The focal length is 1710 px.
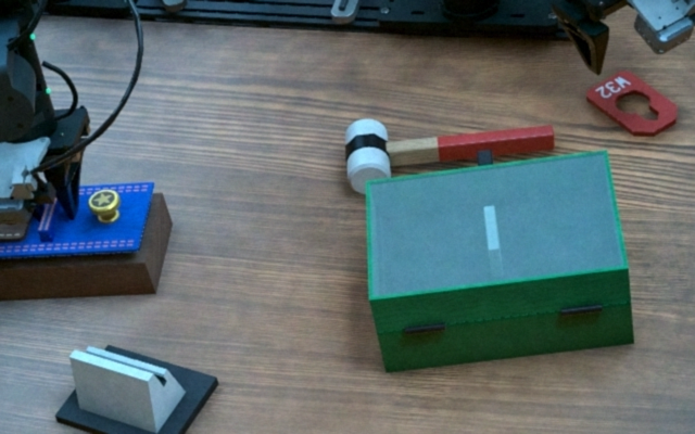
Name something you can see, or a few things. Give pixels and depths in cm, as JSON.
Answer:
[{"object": "card stand", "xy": [175, 403], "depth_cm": 151.6}, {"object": "green box", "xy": [552, 219], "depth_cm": 148.6}, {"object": "tag", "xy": [626, 86], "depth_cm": 173.1}, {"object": "mallet", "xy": [364, 157], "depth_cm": 166.5}, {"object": "button", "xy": [104, 211], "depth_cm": 161.3}]

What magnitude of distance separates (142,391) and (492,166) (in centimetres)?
37.2

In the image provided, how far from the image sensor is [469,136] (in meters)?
1.686

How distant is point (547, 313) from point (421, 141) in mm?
289

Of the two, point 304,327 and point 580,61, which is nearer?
point 304,327

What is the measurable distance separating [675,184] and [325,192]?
343 millimetres

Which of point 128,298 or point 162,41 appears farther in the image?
point 162,41

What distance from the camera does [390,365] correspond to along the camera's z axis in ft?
4.957

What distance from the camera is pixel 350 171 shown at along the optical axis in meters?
1.667

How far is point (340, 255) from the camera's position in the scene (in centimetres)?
163.6

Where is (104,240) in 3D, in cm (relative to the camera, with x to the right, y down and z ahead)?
(-22.9, 2.2, 161.6)

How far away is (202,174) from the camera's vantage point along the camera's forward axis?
175.4cm

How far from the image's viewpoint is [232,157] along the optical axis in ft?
5.789

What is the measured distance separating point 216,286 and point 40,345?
0.573ft

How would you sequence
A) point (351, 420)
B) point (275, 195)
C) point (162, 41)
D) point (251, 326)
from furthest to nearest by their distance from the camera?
point (162, 41) > point (275, 195) > point (251, 326) > point (351, 420)

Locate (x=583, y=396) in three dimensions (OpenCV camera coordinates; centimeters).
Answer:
(20.2, 15.4, 146.3)

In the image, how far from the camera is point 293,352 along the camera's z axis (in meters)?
1.556

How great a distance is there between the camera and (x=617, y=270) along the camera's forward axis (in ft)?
4.696
